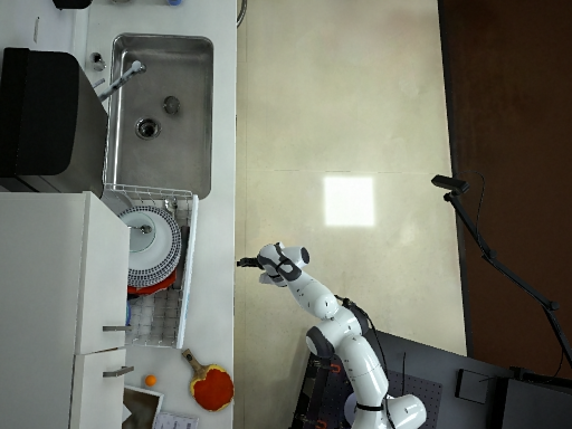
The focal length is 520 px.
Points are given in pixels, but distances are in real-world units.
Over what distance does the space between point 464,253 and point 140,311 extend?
1.94 metres

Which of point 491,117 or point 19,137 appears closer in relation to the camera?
point 19,137

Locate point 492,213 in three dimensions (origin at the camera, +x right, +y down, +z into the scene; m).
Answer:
(1.239, -0.003, 3.138)

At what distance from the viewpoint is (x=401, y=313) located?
2952 mm

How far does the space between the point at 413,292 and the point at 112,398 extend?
6.679ft

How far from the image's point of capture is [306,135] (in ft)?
10.23

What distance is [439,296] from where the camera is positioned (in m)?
3.00

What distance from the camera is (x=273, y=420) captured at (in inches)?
108.49

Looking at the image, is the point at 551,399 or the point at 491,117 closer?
the point at 551,399

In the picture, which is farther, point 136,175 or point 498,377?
point 136,175

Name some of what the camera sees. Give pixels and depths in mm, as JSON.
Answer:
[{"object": "dish rack", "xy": [114, 197], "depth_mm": 2043}, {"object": "closed cabinet door", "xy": [97, 400], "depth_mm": 1167}, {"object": "red paddle", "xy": [212, 377], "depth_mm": 1940}, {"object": "dinner plate", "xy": [179, 242], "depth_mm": 1951}]

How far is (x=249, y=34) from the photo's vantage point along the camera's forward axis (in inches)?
126.85

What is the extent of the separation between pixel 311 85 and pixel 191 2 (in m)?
1.09

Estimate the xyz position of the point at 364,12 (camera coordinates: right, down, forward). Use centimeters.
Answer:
(50.4, -129.1, 334.2)

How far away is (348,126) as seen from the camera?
316.1cm

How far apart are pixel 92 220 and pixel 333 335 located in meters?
0.87

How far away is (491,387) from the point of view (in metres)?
2.10

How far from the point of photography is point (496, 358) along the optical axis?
2.95 metres
